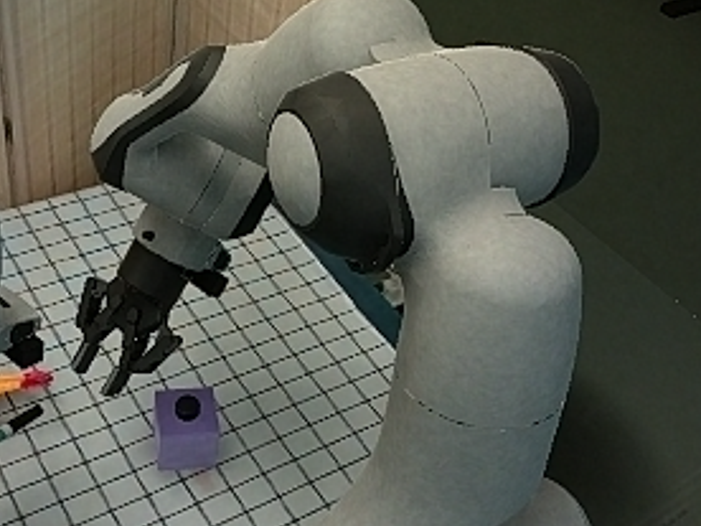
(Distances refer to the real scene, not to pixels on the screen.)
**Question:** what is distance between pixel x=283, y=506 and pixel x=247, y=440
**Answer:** ~10.5 cm

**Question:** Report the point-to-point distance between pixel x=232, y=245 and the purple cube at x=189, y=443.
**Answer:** ~42.6 cm

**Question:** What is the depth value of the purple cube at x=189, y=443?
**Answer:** ~113.8 cm

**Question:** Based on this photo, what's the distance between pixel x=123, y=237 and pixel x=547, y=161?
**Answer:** ~97.8 cm

